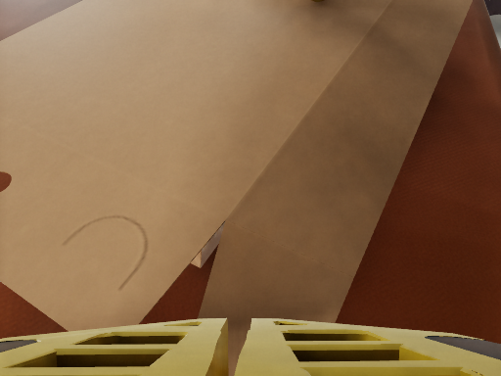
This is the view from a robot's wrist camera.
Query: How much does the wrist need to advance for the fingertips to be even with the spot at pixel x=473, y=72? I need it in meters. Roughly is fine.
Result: 0.18
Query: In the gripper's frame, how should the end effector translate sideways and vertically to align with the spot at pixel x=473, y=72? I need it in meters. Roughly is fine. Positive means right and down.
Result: 0.14, -0.07
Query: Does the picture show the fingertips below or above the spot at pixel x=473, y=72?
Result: below
